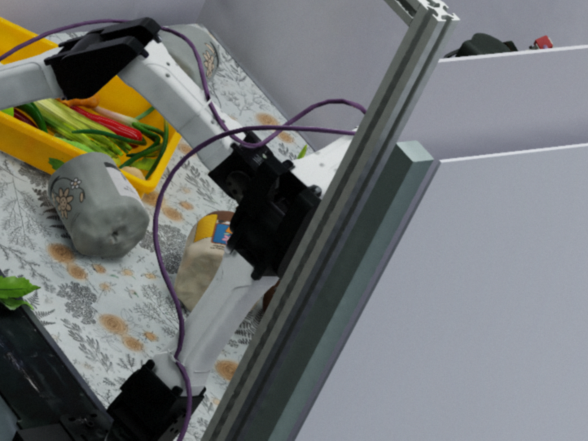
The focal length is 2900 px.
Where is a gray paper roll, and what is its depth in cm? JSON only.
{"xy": [103, 222], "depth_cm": 398.4}
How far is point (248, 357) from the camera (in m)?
3.031
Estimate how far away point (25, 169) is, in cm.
414.1
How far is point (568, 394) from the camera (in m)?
3.332
